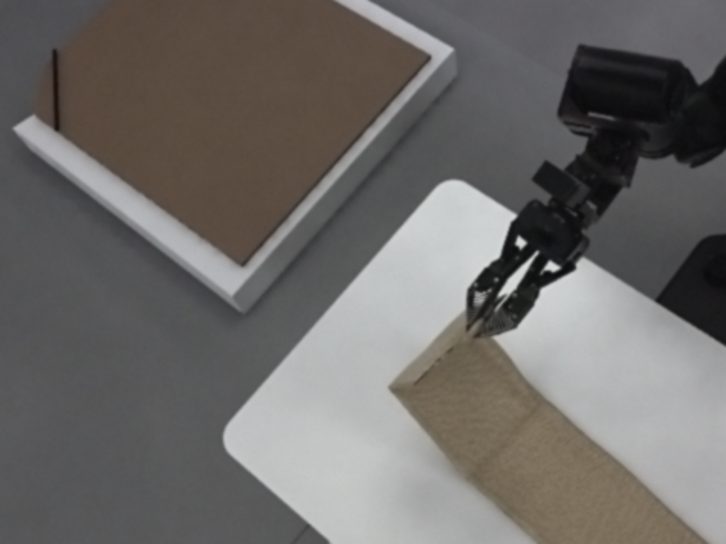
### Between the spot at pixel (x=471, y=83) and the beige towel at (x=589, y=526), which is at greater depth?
spot at pixel (x=471, y=83)

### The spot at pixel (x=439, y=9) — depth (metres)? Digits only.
2.74

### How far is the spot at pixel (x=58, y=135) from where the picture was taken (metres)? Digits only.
2.60

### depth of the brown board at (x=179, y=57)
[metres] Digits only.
2.63

